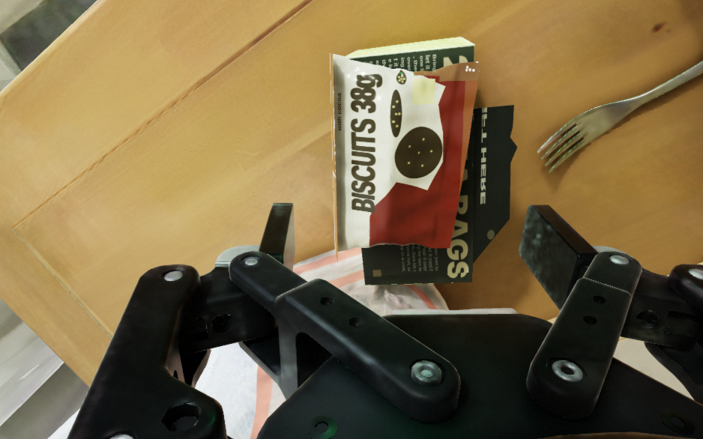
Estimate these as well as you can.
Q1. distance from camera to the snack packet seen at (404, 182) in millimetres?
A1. 220 millimeters

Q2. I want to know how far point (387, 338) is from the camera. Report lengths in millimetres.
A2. 86 millimeters

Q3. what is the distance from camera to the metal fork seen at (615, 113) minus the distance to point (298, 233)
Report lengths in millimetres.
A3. -78 millimeters

